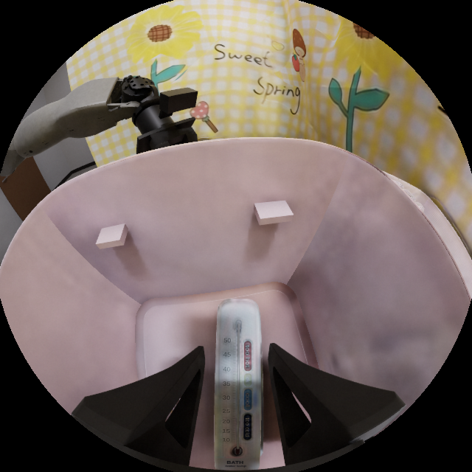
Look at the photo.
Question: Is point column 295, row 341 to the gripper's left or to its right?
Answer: Right

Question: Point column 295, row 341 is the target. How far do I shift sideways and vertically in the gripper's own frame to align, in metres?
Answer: Right by 0.050 metres / down by 0.021 metres

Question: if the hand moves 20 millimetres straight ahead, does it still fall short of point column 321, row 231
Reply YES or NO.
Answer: NO

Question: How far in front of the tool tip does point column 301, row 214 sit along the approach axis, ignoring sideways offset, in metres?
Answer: Around 0.009 metres

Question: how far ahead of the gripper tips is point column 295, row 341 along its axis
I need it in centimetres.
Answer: Around 3.3 centimetres

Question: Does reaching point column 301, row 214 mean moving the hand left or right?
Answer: Right

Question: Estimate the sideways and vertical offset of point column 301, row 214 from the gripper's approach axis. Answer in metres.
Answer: Right by 0.036 metres / up by 0.081 metres

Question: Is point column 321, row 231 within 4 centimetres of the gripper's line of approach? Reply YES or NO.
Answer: NO

